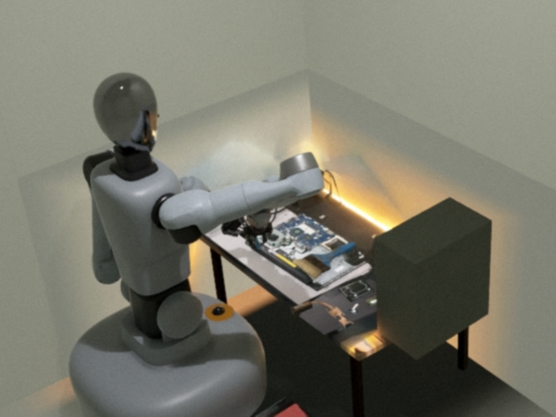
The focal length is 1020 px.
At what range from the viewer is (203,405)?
2.964 metres

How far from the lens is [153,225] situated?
9.122ft

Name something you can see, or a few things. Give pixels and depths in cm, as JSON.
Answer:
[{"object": "white desk mat", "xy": [287, 281], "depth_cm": 325.1}, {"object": "large dark box", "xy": [417, 280], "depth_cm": 273.8}, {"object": "hard drive", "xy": [352, 289], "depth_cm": 316.7}, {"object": "dark grey laptop cover", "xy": [336, 296], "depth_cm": 315.3}]

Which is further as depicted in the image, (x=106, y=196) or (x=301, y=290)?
(x=301, y=290)

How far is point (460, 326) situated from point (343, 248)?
53.8 centimetres

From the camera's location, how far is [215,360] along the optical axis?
3.057 metres

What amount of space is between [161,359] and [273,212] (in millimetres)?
797

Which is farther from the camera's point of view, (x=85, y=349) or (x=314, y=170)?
(x=85, y=349)

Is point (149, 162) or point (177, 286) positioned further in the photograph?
point (177, 286)

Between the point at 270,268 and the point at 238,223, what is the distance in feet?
0.621

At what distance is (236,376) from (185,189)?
0.586 metres

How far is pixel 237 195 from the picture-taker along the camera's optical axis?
2669 millimetres

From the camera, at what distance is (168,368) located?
303.4 cm

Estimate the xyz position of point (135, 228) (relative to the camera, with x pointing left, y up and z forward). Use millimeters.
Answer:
(390, -56, 2777)

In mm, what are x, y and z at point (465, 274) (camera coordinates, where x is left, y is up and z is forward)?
(-529, -185, 2872)

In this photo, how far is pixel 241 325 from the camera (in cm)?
319.6

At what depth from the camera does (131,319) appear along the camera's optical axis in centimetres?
313.6

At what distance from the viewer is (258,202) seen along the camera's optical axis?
104.93 inches
